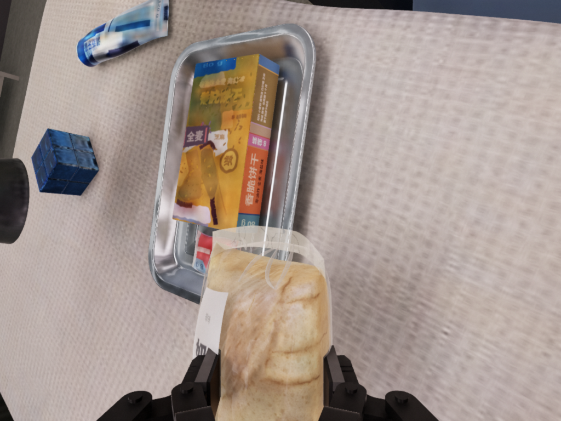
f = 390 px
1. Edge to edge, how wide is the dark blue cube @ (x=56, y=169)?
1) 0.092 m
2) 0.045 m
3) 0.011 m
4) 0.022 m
1)
